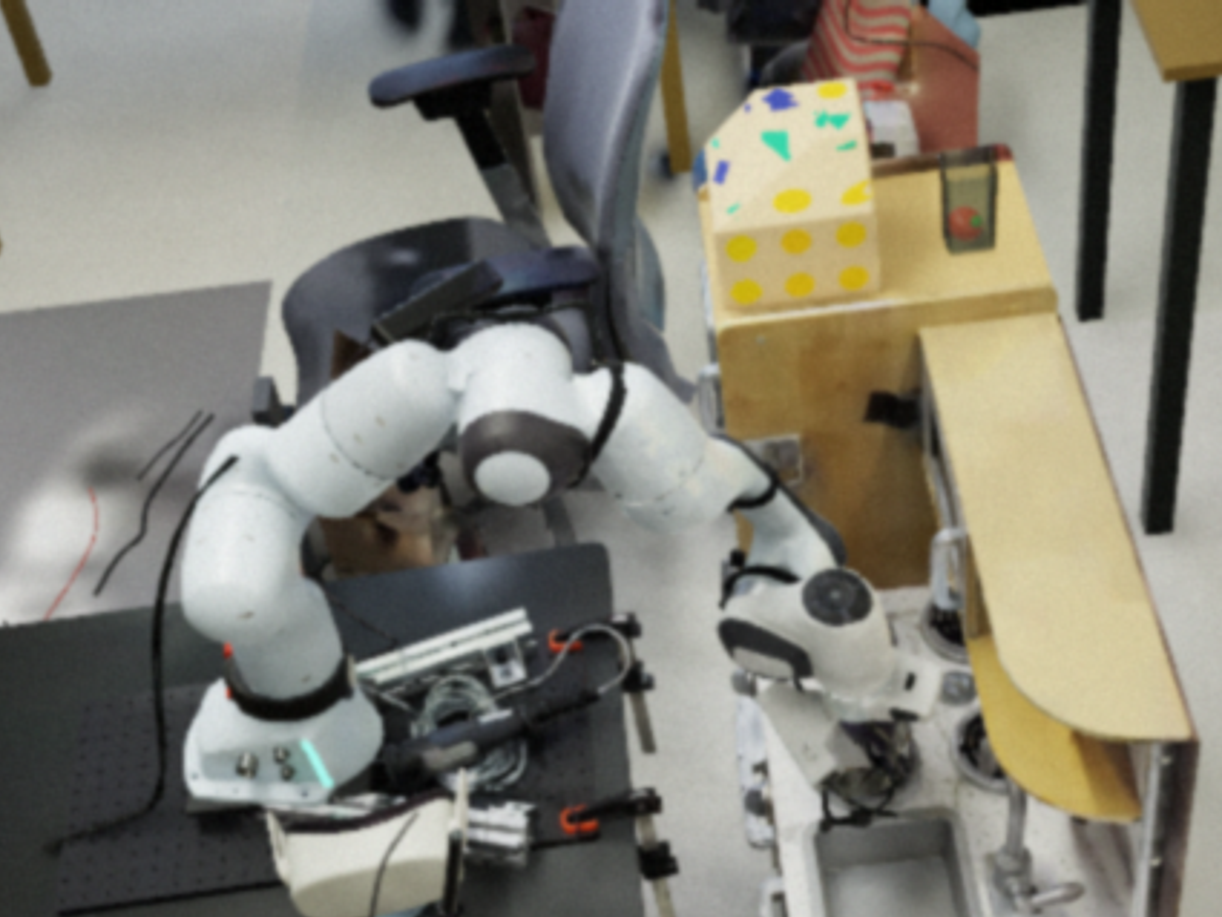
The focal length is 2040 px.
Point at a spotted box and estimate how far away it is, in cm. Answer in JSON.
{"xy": [769, 179], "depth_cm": 225.5}
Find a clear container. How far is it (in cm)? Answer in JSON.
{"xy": [967, 171], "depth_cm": 234.2}
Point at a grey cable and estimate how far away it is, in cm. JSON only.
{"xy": [424, 725], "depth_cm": 232.9}
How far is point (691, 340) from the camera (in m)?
3.892
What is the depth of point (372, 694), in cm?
233.0
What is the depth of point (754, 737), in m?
2.632
